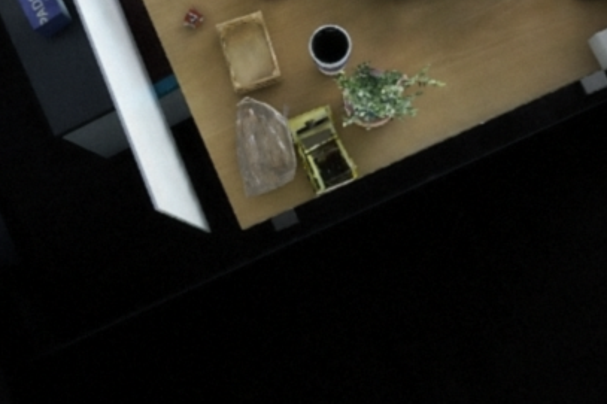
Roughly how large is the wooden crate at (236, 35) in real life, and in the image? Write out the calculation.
Real span ≈ 17.1 cm
Edges: (237, 18), (259, 87)
Span in the image = √((259 − 237)² + (87 − 18)²) = 72 px
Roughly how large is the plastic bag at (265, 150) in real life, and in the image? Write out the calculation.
Real span ≈ 19.8 cm
Edges: (258, 101), (271, 189)
Span in the image = √((271 − 258)² + (189 − 101)²) = 89 px
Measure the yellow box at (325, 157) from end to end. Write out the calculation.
Real span ≈ 18.1 cm
Edges: (307, 111), (337, 186)
Span in the image = √((337 − 307)² + (186 − 111)²) = 81 px
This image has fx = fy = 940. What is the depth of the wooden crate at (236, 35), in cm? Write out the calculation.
Depth = focal length × real span ÷ span in the image = 940 × 17.1 ÷ 72 = 223.3 cm
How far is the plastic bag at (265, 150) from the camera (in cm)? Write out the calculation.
Depth = focal length × real span ÷ span in the image = 940 × 19.8 ÷ 89 = 209.1 cm
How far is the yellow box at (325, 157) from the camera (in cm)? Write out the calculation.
Depth = focal length × real span ÷ span in the image = 940 × 18.1 ÷ 81 = 210.0 cm
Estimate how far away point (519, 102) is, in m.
2.119
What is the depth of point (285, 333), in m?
2.875
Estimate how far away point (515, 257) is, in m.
2.823
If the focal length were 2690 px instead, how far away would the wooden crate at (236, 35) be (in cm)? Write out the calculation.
Depth = focal length × real span ÷ span in the image = 2690 × 17.1 ÷ 72 = 638.9 cm
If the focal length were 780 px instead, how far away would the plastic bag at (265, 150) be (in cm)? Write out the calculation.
Depth = focal length × real span ÷ span in the image = 780 × 19.8 ÷ 89 = 173.5 cm
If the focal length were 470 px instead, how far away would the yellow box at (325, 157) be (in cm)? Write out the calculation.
Depth = focal length × real span ÷ span in the image = 470 × 18.1 ÷ 81 = 105.0 cm
